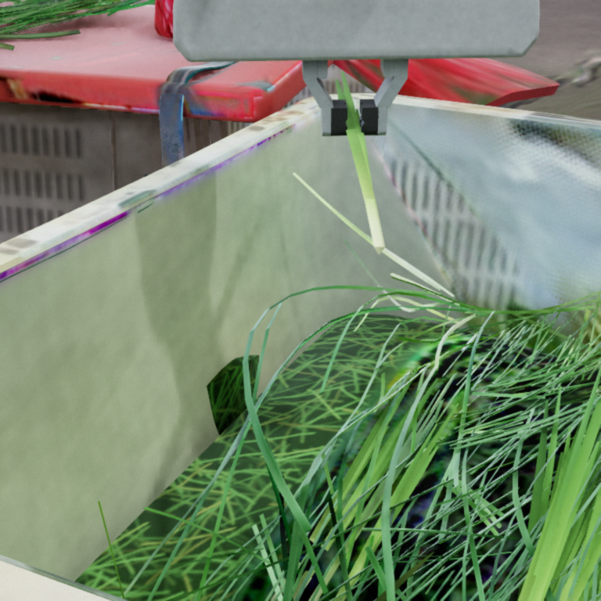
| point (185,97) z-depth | 0.883 m |
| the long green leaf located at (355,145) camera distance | 0.610 m |
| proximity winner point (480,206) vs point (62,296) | Point (62,296) |
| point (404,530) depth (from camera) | 0.618 m |
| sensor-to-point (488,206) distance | 0.908 m |
